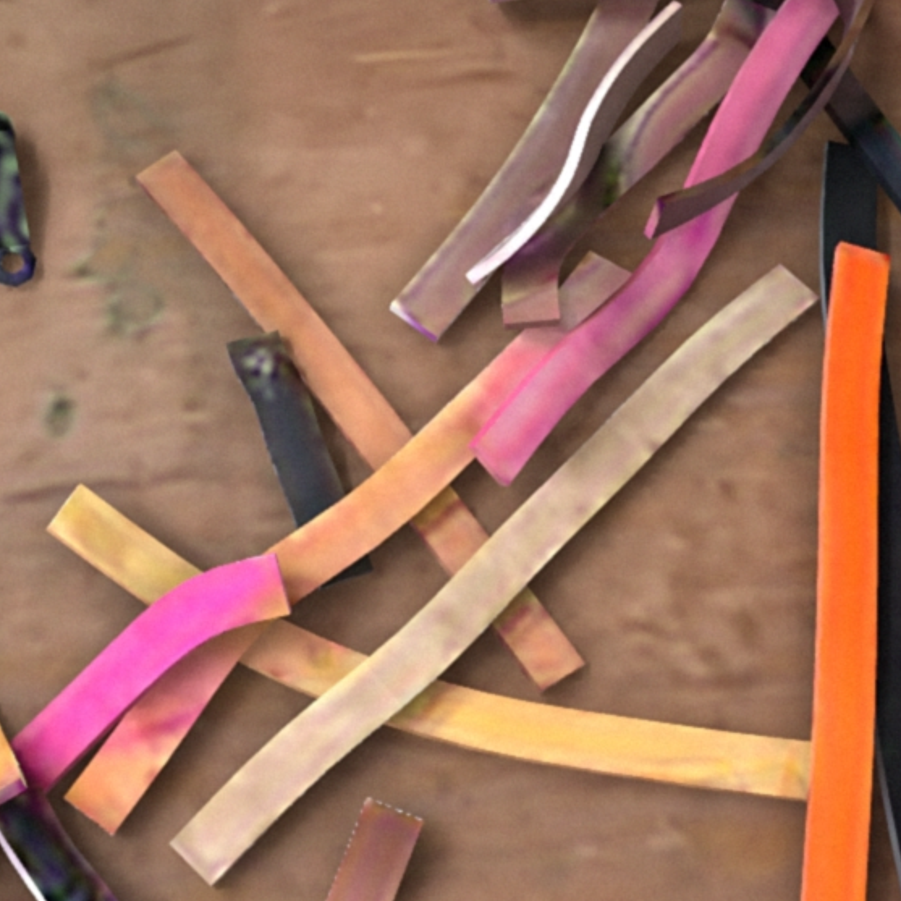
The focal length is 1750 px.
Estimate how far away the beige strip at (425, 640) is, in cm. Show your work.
True span ≈ 13.9 cm
Edge pixels: (191, 865), (799, 281)
Span in pixels = √((799 - 191)² + (865 - 281)²) = 843 px
Depth = focal length · true span / span in pixels = 1750 · 13.9 / 843 = 28.9 cm
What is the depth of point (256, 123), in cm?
31.0
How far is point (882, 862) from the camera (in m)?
0.259
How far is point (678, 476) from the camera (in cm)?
28.4
